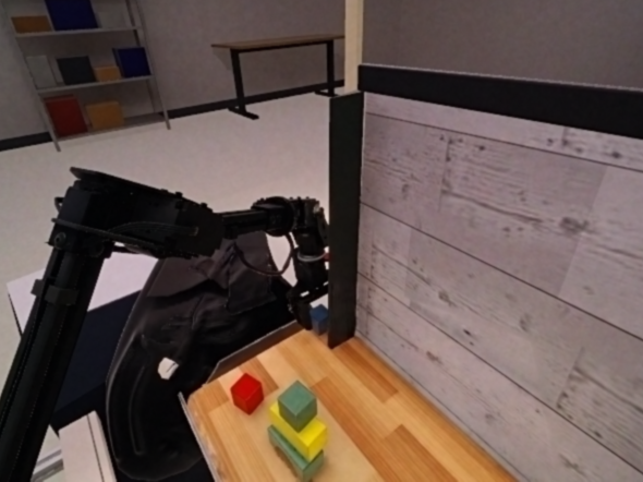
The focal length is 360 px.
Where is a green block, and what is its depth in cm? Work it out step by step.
Location: (301, 404)
Edge pixels: (283, 391), (311, 419)
Size in the image = sqrt((311 - 283)^2 + (419 - 391)^2) = 40 px
True size ≈ 4.1 cm
Depth = focal length * true size / size in the image = 360 * 4.1 / 40 = 36.9 cm
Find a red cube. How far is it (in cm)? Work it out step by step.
Location: (244, 387)
Edge pixels: (236, 406), (258, 380)
Size in the image = sqrt((258 - 236)^2 + (406 - 380)^2) = 34 px
True size ≈ 4.2 cm
Depth = focal length * true size / size in the image = 360 * 4.2 / 34 = 44.5 cm
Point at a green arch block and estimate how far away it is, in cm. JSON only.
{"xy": [295, 457], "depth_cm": 37.2}
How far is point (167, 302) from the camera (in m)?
0.647
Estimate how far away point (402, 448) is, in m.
0.401
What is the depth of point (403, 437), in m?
0.411
